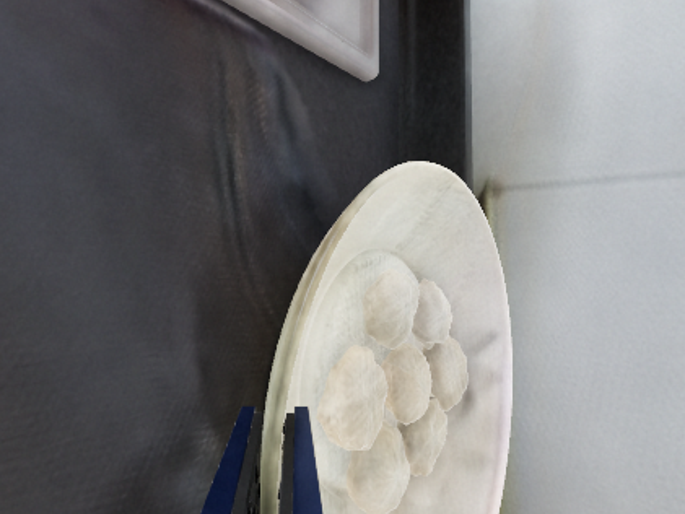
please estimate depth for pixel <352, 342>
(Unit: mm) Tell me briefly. From where the picture was taken, pixel <352, 342> is about 133 mm away.
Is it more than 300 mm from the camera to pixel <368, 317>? No.
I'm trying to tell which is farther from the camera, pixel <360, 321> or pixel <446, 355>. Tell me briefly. Of pixel <360, 321> and pixel <446, 355>, the more distant from the viewpoint is pixel <446, 355>.
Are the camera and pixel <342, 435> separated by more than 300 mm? No.
